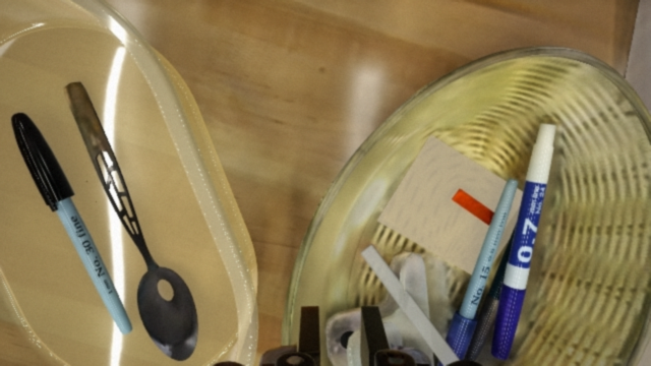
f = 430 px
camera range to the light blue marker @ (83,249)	251 mm
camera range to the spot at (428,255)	259 mm
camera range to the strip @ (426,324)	236 mm
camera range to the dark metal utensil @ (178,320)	266 mm
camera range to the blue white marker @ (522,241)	239 mm
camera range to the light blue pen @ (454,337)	252 mm
